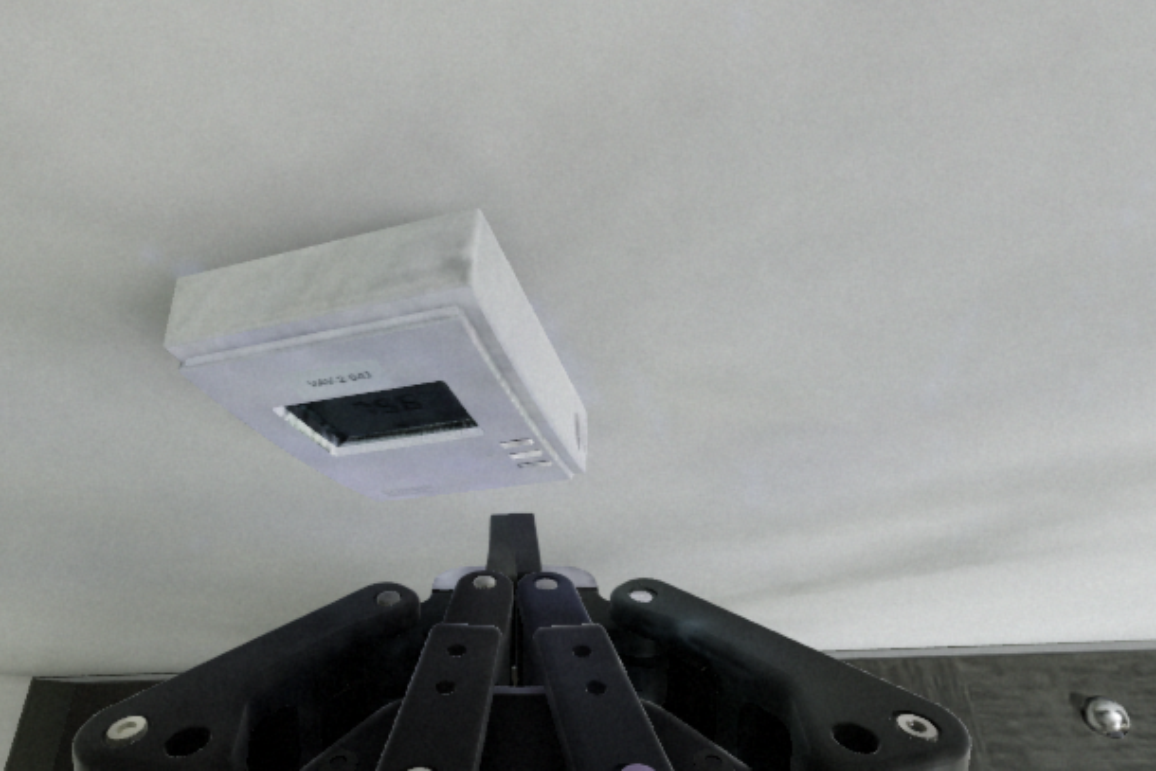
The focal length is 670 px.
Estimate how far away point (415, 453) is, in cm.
20.4
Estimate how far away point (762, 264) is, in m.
0.165
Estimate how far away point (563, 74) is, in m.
0.117
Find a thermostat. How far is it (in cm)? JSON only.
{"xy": [442, 376], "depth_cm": 16.3}
